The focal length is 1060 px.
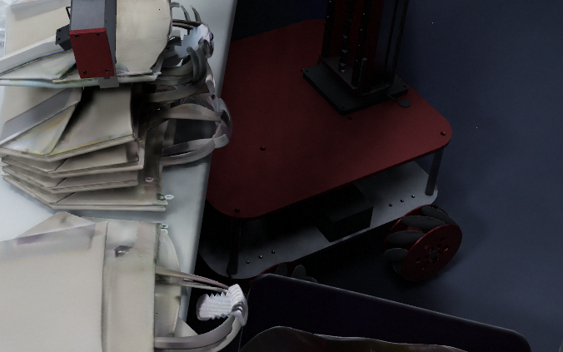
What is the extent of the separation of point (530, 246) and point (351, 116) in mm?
591

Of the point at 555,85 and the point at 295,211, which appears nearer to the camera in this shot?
the point at 295,211

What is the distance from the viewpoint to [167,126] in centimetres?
164.5

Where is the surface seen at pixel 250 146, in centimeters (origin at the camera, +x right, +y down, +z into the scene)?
(-6.7, -6.2, 225.2)

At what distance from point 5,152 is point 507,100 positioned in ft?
6.064

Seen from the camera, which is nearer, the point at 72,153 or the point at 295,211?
the point at 72,153

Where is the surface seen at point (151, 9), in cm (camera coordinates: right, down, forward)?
(-19.5, -24.9, 158.0)

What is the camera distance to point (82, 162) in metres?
1.459

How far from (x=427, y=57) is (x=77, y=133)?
1851mm

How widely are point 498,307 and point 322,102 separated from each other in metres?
0.620

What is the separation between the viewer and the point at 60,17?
1.577 m

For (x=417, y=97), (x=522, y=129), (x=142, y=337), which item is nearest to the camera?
(x=142, y=337)

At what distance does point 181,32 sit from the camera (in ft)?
6.108

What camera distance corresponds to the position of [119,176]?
4.874 feet

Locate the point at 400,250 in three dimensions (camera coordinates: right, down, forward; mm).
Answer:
(264, 165, 2350)

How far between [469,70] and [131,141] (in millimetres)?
1819

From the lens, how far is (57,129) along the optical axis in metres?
1.445

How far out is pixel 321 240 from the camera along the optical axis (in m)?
2.314

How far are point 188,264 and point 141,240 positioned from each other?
73mm

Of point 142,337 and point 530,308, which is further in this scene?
point 530,308

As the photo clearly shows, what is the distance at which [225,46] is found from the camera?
1848mm

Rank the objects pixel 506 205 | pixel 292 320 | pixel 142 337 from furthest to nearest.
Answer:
1. pixel 506 205
2. pixel 292 320
3. pixel 142 337

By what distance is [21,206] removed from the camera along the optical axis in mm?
1515
